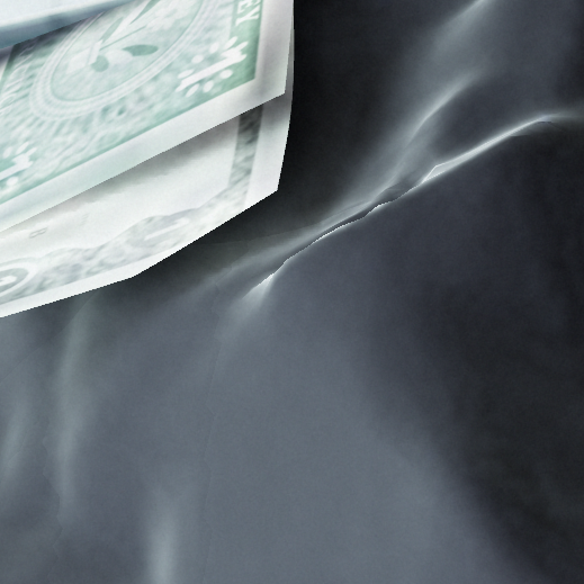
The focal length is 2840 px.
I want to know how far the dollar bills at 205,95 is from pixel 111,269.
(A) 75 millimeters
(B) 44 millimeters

B

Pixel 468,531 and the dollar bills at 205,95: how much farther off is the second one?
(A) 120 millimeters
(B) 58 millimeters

A

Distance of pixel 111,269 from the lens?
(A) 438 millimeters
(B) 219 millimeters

A

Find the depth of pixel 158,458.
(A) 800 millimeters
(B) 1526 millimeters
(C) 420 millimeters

C

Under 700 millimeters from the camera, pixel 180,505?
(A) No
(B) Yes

B

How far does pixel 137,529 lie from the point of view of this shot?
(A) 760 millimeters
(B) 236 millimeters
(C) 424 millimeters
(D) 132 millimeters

C

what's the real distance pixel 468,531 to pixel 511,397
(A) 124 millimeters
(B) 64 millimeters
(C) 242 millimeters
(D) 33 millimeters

D

